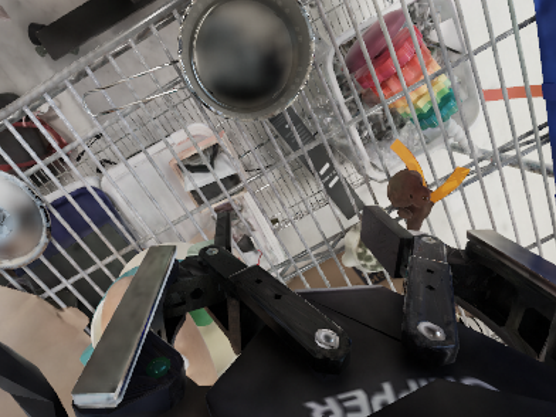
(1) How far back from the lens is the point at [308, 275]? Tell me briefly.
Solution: The depth of the point at [308, 275] is 1.172 metres.
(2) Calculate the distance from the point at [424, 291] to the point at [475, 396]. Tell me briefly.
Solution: The point at [424, 291] and the point at [475, 396] sit about 0.051 metres from each other.
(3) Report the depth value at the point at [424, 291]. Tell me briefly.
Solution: Along the camera's viewing axis, the point at [424, 291] is 0.092 metres out.
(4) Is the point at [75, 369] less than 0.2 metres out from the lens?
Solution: No
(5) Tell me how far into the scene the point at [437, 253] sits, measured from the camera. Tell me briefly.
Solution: From the viewpoint of this photo, the point at [437, 253] is 0.119 metres away.
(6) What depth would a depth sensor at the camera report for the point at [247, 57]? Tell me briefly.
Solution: The point at [247, 57] sits 0.224 metres from the camera.
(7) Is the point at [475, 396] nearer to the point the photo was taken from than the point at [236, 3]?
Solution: Yes
